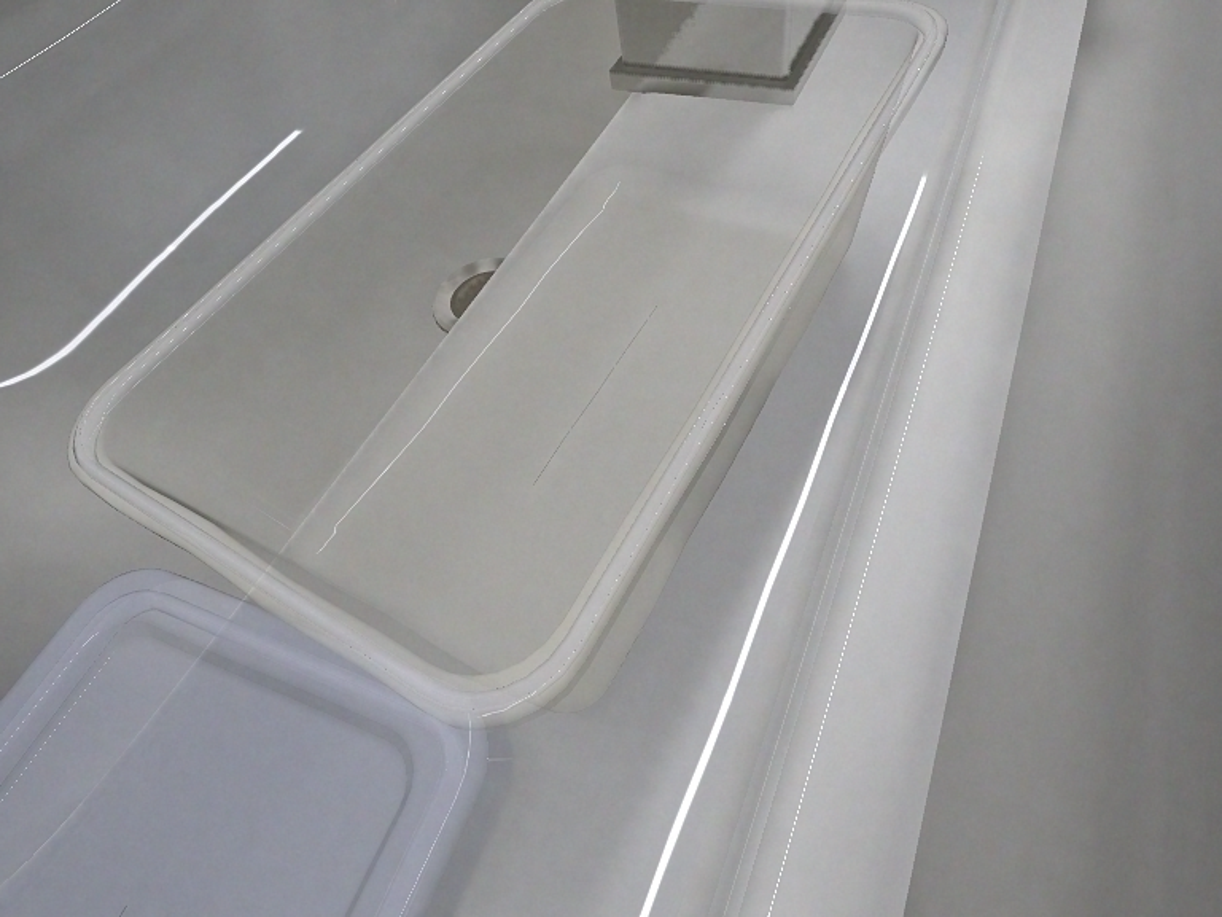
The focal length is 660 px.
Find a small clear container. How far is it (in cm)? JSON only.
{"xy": [473, 225], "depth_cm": 13.7}
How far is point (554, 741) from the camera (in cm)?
10.1
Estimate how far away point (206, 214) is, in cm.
38.0
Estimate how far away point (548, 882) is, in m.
0.091
